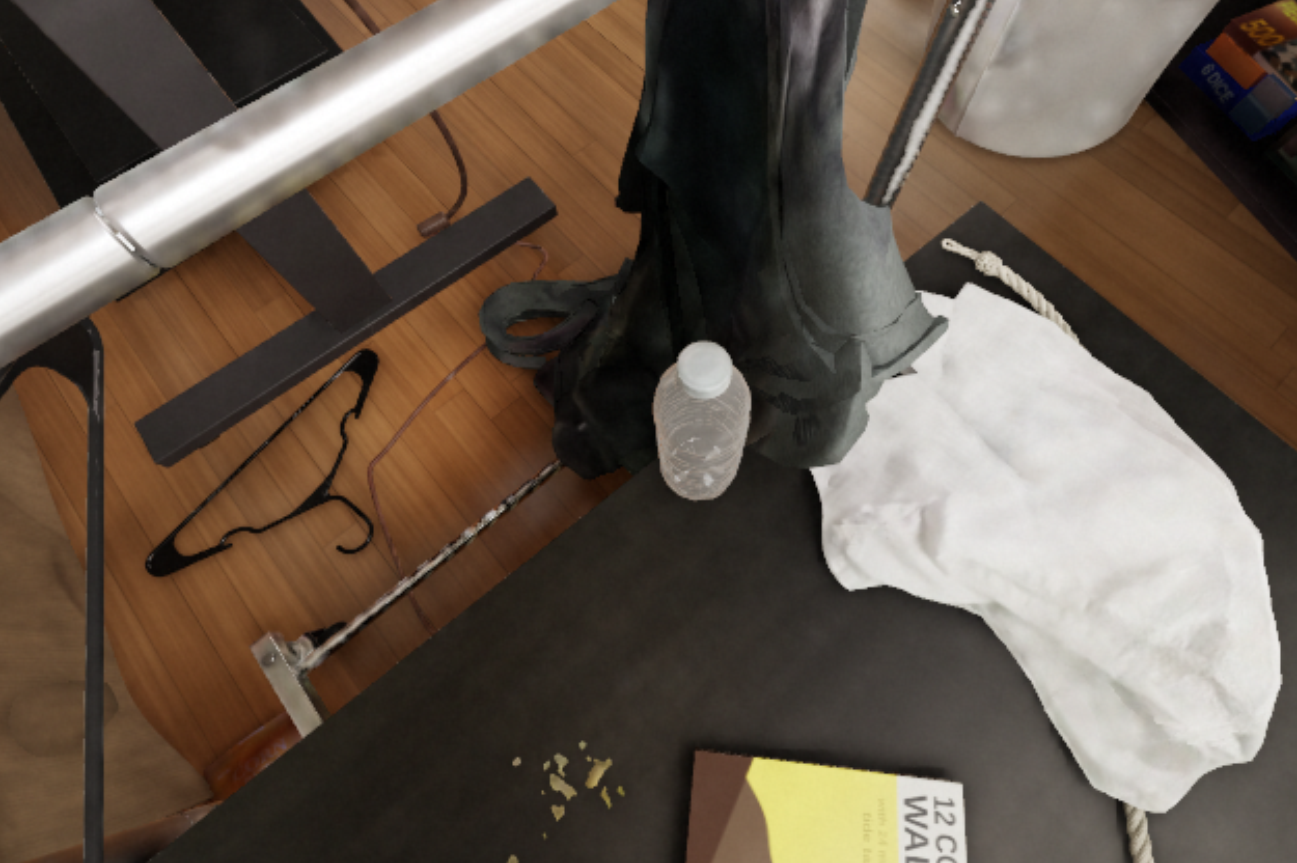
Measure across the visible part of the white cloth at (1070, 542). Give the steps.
Real size ≈ 20.6 cm
Edge pixels: (996, 634), (1170, 418)
Size in pixels = sqrt((1170 - 996)^2 + (634 - 418)^2) = 277 px
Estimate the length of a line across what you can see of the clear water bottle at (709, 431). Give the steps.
Real size ≈ 5.5 cm
Edge pixels: (656, 430), (746, 433)
Size in pixels = sqrt((746 - 656)^2 + (433 - 430)^2) = 90 px
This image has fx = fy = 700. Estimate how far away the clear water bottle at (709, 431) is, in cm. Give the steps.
Depth = focal length * real size / size in pixels = 700 * 5.5 / 90 = 42.8 cm
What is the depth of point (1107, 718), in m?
0.46
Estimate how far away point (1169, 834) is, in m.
0.46
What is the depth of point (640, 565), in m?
0.52
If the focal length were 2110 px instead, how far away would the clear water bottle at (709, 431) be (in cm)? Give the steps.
Depth = focal length * real size / size in pixels = 2110 * 5.5 / 90 = 128.9 cm
